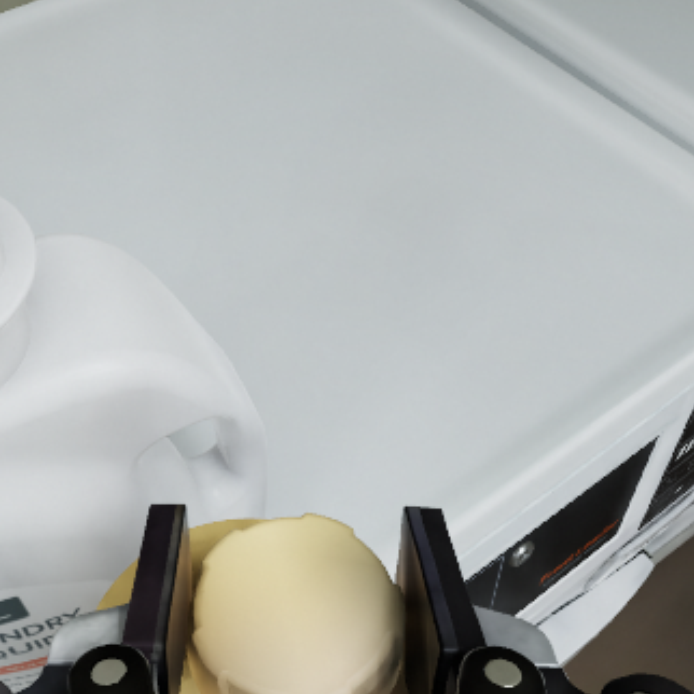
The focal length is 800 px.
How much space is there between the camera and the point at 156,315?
26.2 cm

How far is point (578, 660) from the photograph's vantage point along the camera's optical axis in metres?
1.566

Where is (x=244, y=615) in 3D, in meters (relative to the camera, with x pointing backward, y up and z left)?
(-0.137, -0.048, 0.018)

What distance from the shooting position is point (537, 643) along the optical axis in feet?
0.416

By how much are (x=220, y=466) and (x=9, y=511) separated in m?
0.138

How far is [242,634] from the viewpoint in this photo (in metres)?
0.135

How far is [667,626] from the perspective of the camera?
1.632m

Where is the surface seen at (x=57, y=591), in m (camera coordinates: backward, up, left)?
(-0.271, -0.088, 0.105)

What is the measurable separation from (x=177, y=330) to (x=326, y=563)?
0.141 metres

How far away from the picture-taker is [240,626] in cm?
13.5

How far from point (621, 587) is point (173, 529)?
85.0 centimetres

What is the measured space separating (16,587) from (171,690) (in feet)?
0.536

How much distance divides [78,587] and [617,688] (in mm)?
217

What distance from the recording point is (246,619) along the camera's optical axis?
13.6 cm

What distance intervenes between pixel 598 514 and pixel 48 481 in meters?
0.490

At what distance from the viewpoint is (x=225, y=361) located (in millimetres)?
323

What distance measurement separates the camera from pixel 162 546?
0.445ft

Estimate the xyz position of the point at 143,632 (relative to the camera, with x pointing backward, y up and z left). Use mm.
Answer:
(-117, -44, 32)
